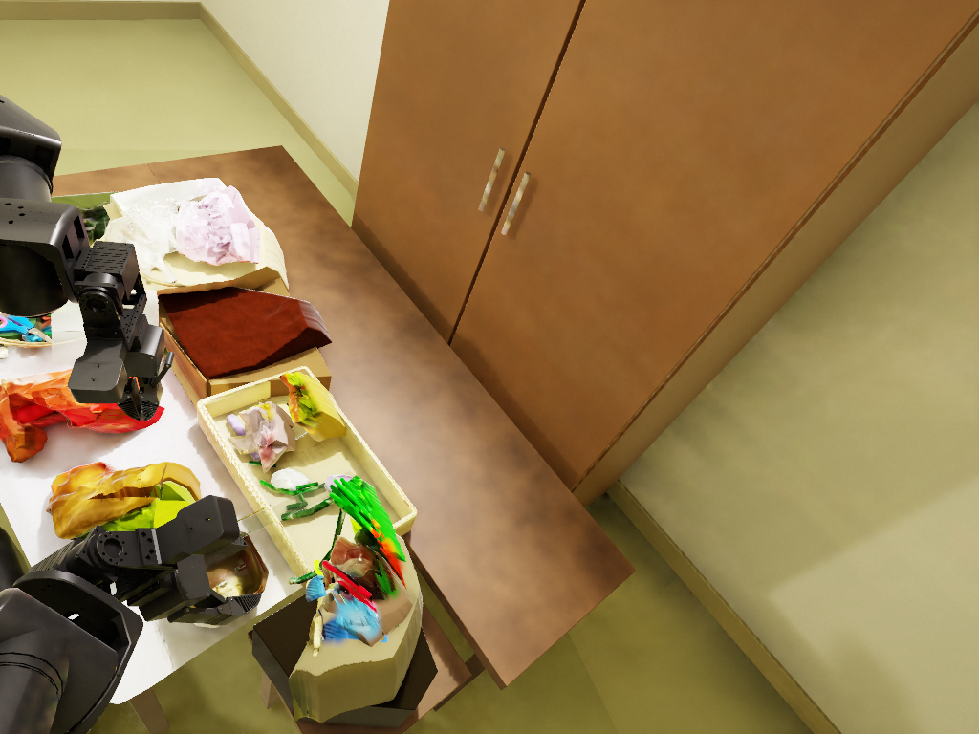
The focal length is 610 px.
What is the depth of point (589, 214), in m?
1.125
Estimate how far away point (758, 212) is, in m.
0.893
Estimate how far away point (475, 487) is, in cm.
123.6
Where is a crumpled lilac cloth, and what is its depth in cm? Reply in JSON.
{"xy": [226, 239], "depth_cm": 117.3}
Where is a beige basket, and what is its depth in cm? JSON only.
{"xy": [381, 580], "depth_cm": 86.7}
